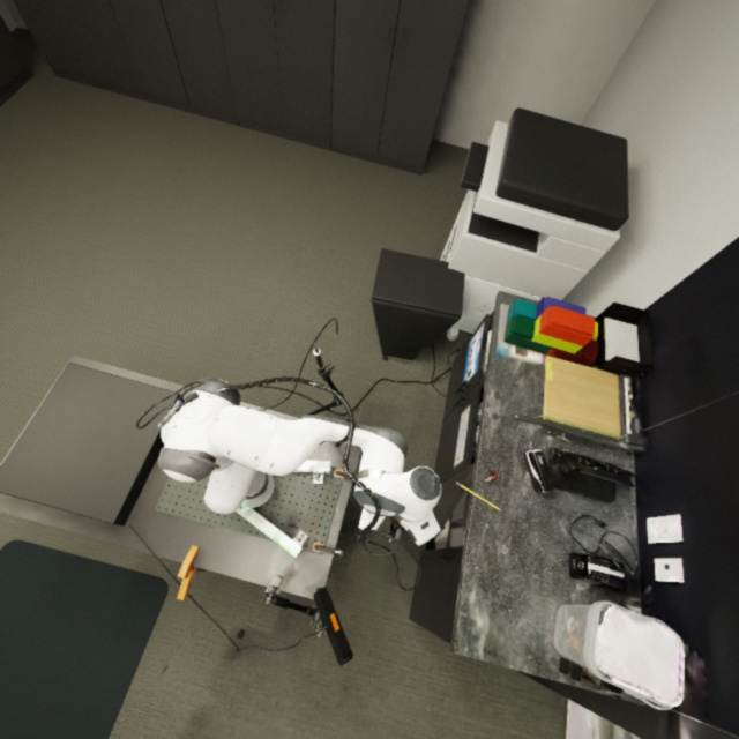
How far is the black hole punch located at (x=595, y=483) from where the picture was taken in feet?
5.1
How far is the green toy block located at (x=521, y=327) from where the picture was taken in feet?
5.7
How far is the black cabinet located at (x=468, y=366) from where the picture was taken in feet?
7.1
How far is the clear plastic tub located at (x=633, y=650) from where the picture was taken in feet?
3.6
How far is the spot at (x=478, y=662) from where the picture was taken in feet?
6.6
How far is the spot at (x=210, y=493) from where the picture was taken in feet?
3.5
Who's farther from the camera here, the spot at (x=196, y=331) or the spot at (x=544, y=209)?
spot at (x=196, y=331)
